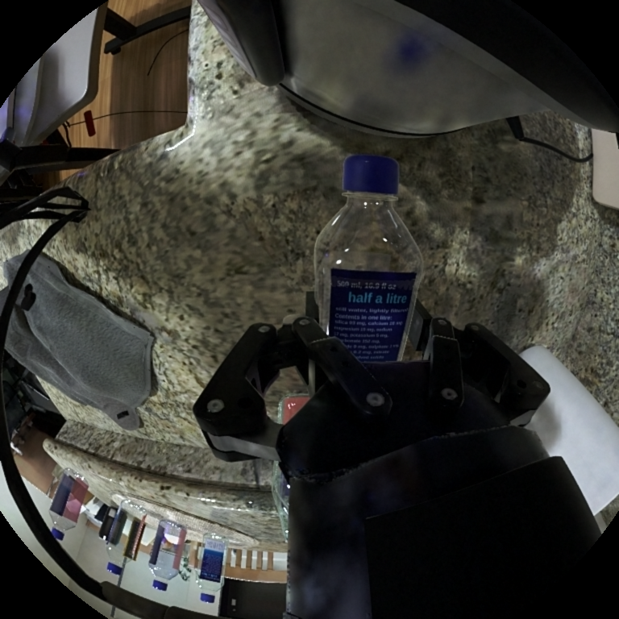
Question: Estimate depth: the round woven placemat seen at <199, 527>.
A) 8.1 in
B) 14.6 in
C) 26.2 in
Answer: B

Question: Find the depth of the spot at <143, 147>.
A) 4.1 in
B) 7.2 in
Answer: B

Question: Camera-to-water bottle seen at <165, 554> range?
A) 11.2 in
B) 6.0 in
Answer: A

Question: Tell me how far it is between the water bottle seen at <165, 554> and the round woven placemat seen at <199, 527>.
A) 4.3 in
B) 6.3 in
Answer: A

